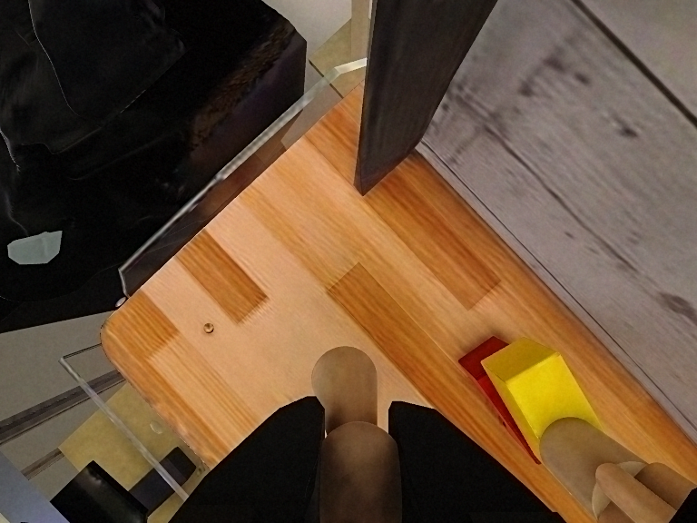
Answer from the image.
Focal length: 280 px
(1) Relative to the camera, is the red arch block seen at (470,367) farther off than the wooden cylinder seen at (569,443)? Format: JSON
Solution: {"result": true}
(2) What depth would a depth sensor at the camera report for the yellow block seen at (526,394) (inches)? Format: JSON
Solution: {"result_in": 5.1}
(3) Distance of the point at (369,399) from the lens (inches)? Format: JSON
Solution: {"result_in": 3.1}
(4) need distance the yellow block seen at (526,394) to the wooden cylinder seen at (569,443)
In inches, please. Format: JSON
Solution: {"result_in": 0.8}
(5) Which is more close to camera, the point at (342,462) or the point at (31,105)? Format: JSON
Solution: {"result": "point at (342,462)"}
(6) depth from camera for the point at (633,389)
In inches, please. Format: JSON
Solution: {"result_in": 7.3}
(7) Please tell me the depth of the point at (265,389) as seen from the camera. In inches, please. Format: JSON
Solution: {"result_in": 7.6}
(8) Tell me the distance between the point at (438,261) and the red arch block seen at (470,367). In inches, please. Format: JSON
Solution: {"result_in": 2.6}
